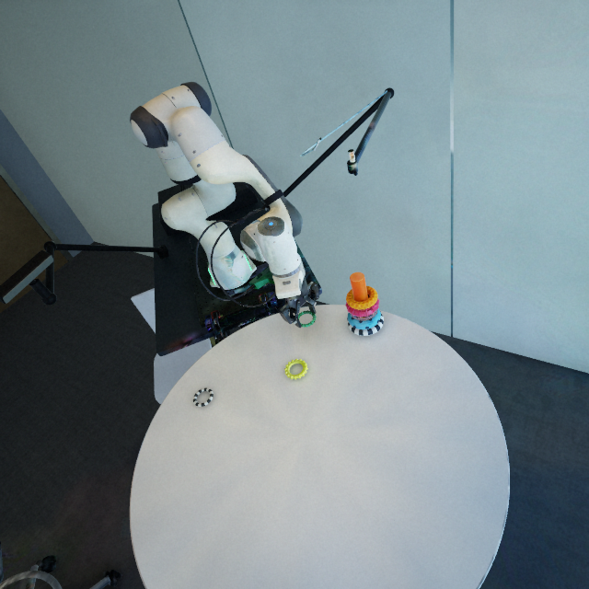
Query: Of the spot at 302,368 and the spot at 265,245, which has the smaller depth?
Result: the spot at 265,245
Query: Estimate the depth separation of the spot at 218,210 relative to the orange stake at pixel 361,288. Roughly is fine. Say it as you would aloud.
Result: twenty-five centimetres
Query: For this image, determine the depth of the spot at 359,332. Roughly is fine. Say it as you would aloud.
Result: one hundred nineteen centimetres
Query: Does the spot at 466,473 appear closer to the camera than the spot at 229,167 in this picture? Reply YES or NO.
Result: YES
